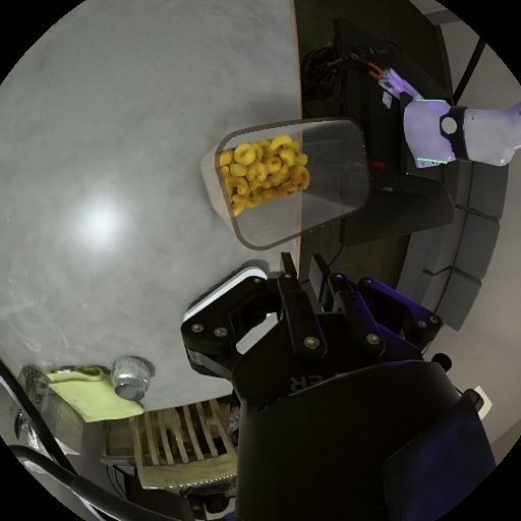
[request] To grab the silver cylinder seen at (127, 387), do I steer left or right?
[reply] left
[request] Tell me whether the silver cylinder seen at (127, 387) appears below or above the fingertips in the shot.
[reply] below
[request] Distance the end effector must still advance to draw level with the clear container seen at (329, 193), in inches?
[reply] 4.8 in
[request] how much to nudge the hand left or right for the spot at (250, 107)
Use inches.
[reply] left: 1.9 in
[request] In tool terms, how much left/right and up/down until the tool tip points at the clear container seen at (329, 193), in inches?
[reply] right: 2.2 in, up: 1.7 in
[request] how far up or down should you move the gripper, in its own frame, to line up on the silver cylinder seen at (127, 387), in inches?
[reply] down: 10.1 in
